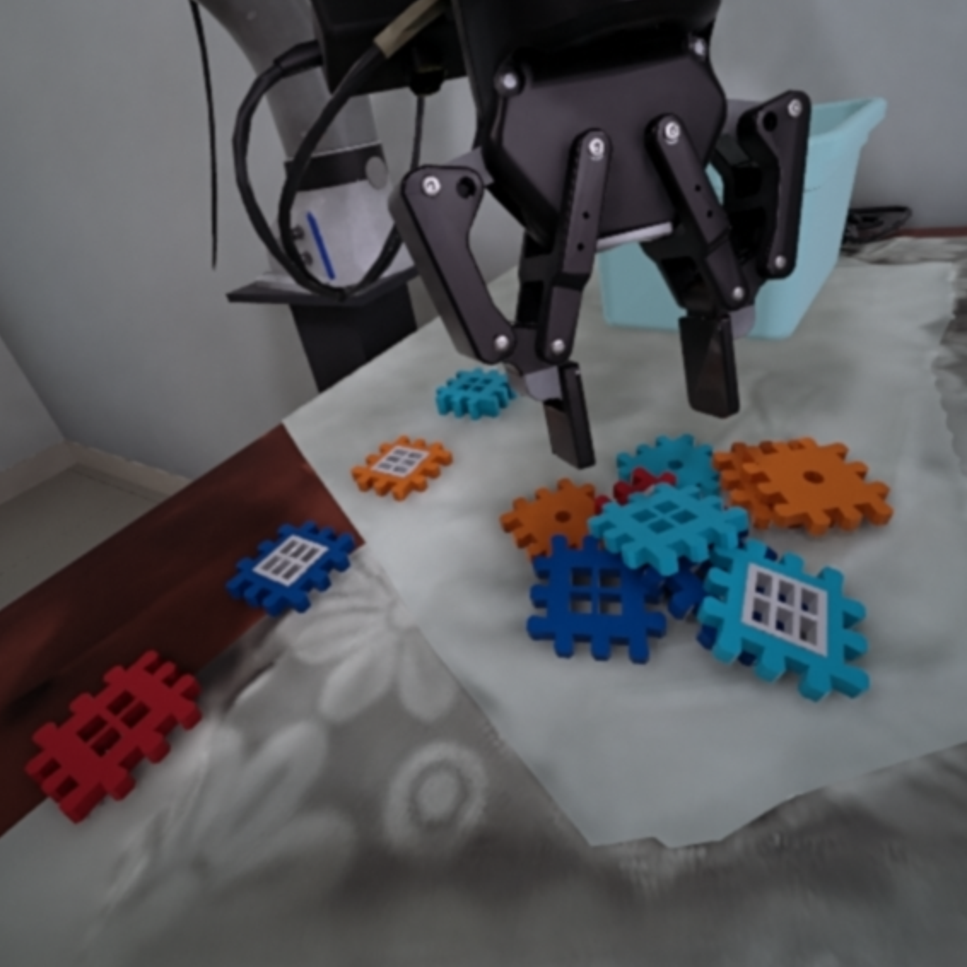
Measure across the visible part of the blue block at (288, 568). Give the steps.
True span ≈ 4.8 cm
Edge pixels: (253, 607), (328, 527)
Apparent span = sqrt((328 - 253)^2 + (607 - 527)^2) = 110 px
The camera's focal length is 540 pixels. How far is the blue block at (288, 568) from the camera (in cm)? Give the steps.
Distance = focal length * true span / apparent span = 540 * 4.8 / 110 = 23.6 cm
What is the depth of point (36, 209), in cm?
141.7
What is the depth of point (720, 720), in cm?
16.3
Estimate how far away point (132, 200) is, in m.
1.186
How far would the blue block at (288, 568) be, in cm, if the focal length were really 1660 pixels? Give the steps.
Distance = focal length * true span / apparent span = 1660 * 4.8 / 110 = 72.4 cm
